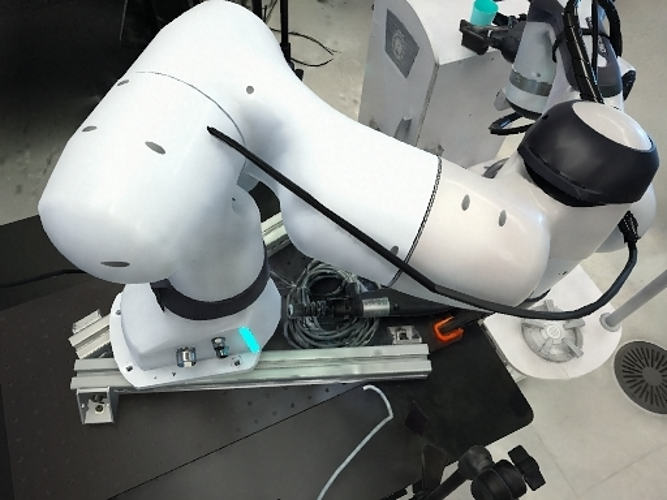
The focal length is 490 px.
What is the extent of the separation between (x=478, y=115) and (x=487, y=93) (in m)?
0.065

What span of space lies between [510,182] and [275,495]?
466 mm

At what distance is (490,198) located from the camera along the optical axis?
1.143 feet

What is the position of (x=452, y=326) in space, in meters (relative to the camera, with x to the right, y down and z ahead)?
(0.170, 0.109, 0.694)

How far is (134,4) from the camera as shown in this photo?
2031mm

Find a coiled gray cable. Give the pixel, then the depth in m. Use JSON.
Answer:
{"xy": [332, 340], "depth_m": 0.676}

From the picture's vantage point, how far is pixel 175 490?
596 mm

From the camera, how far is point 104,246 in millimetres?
295

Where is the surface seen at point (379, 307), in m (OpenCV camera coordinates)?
(0.065, 0.082, 0.686)

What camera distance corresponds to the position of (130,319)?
0.573 m

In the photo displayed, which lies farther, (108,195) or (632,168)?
(632,168)

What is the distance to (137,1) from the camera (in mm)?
2026

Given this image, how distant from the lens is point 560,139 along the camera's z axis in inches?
14.58

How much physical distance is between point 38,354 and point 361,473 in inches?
18.31

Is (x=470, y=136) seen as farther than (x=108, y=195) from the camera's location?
Yes

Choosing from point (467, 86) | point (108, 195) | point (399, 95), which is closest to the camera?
point (108, 195)

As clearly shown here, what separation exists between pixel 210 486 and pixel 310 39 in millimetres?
2114

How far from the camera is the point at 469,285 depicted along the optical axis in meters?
0.350
